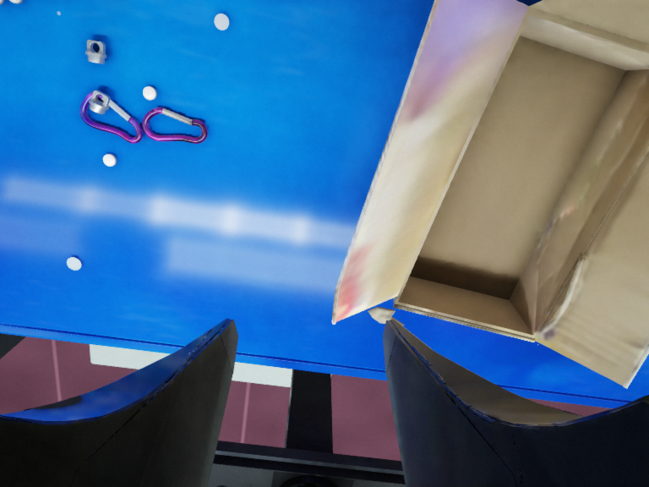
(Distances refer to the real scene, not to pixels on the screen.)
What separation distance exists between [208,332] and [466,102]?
7.42 inches

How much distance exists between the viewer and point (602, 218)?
26.4 centimetres

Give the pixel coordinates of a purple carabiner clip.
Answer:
(158, 112)

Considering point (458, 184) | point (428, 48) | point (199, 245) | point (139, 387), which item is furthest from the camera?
point (199, 245)

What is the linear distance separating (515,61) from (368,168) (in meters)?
0.12

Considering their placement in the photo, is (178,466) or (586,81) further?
(586,81)

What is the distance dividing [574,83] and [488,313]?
0.572ft

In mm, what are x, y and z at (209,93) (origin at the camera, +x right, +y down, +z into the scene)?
(-83, -108, 294)

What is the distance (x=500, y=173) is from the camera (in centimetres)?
31.0

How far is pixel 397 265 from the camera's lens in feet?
0.89

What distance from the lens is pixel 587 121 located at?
296mm

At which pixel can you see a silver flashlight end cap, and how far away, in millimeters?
[100,109], 288 millimeters

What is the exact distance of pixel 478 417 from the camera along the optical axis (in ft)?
0.22

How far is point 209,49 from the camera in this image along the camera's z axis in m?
0.28

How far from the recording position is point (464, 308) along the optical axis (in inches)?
12.24

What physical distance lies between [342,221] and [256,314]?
11.5cm

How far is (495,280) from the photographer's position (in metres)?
0.34

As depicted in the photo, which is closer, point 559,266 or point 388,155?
point 388,155

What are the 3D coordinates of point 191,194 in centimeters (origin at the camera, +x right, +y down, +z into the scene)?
(-10.4, -3.8, 32.2)
